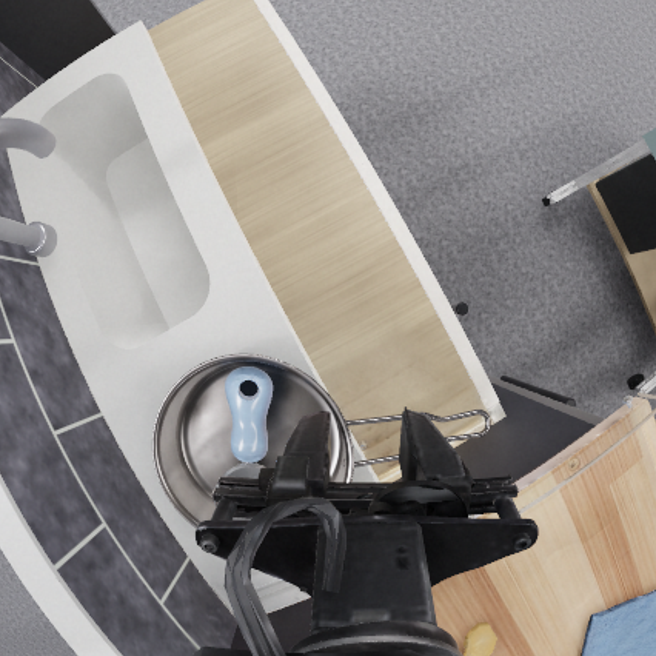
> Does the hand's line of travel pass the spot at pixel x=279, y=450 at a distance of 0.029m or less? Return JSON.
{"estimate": false}
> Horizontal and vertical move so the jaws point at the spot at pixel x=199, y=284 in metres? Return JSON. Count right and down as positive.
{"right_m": -0.119, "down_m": -0.030}
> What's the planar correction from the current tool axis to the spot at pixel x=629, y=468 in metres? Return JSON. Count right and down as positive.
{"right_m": 0.170, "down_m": 0.063}
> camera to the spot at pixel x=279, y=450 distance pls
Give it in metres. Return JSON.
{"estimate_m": 0.219}
